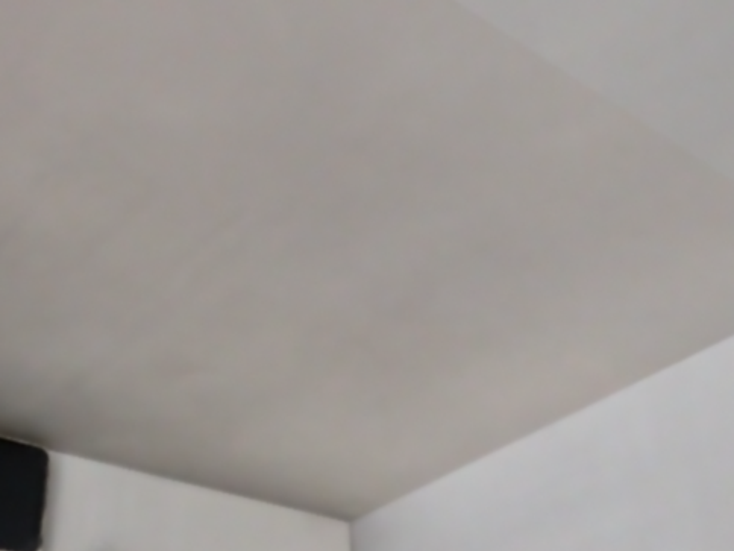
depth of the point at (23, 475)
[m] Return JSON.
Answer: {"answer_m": 0.694}
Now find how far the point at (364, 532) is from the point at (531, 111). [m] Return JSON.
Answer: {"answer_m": 0.474}
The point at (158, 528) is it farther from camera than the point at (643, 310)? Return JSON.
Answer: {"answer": true}
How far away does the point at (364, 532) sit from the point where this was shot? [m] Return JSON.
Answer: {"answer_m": 0.857}
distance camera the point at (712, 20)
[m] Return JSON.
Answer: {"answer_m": 0.439}
